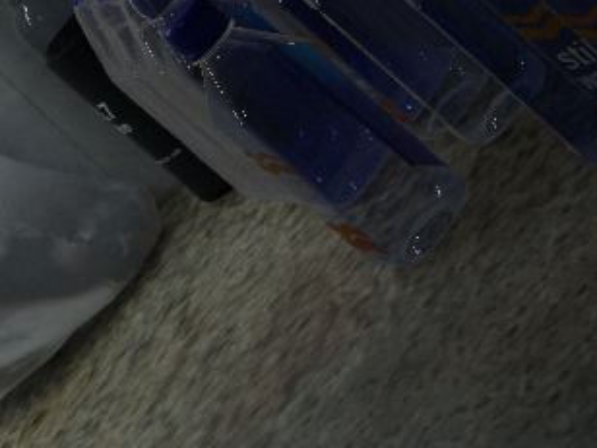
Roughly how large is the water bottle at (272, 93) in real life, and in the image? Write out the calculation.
Actual size ≈ 18.3 cm
Edges: (176, 9), (439, 238)
Apparent size = √((439 − 176)² + (238 − 9)²) = 349 px
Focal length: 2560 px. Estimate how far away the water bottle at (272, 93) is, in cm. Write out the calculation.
Distance = focal length × actual size / apparent size = 2560 × 18.3 / 349 = 134.2 cm
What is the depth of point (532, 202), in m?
1.279
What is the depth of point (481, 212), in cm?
132.7
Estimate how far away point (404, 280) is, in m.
1.350
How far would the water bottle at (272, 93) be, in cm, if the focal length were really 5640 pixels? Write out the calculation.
Distance = focal length × actual size / apparent size = 5640 × 18.3 / 349 = 295.7 cm
